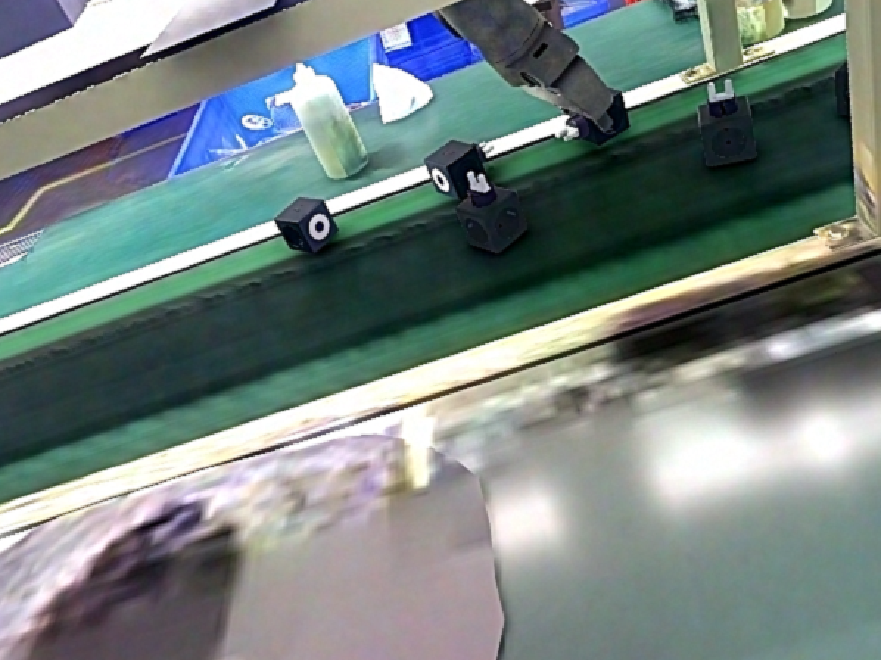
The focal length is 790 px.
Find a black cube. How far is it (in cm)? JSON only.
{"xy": [719, 118], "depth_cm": 90.9}
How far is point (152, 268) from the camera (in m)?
1.25
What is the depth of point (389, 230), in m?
1.09
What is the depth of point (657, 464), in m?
0.64
